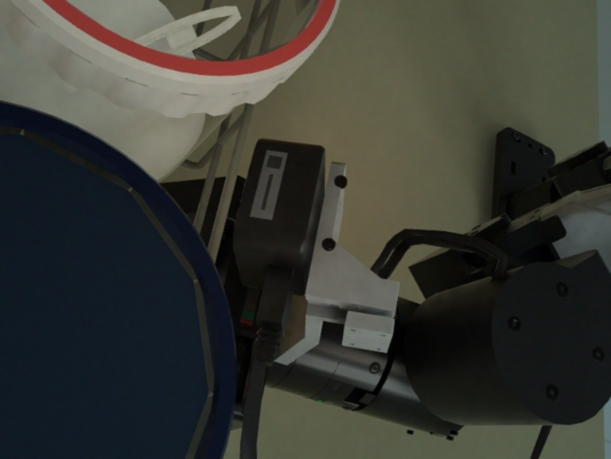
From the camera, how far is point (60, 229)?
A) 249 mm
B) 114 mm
B
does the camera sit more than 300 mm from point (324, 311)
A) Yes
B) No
B
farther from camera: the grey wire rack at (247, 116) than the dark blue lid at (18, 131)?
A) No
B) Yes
B
